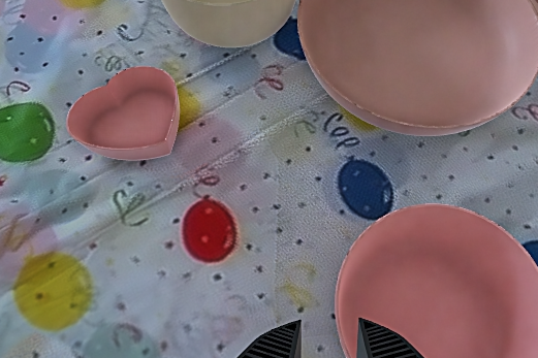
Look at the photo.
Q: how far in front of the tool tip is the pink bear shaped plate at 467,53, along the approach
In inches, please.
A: 8.3 in
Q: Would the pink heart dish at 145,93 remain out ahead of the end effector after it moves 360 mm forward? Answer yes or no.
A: no
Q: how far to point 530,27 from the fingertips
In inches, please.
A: 11.1 in
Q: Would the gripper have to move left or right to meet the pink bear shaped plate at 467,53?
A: right
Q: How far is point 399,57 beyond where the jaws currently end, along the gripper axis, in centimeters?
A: 20.3 cm
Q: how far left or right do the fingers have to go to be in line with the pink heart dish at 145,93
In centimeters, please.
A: 12.9 cm to the left
